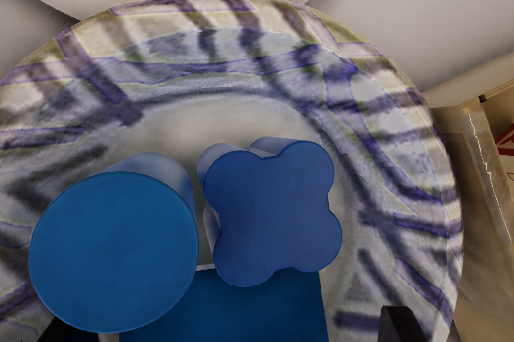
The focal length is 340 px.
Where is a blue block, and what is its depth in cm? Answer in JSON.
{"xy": [125, 270], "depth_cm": 6.2}
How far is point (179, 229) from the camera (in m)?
0.064
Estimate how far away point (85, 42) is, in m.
0.083
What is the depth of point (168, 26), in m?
0.086
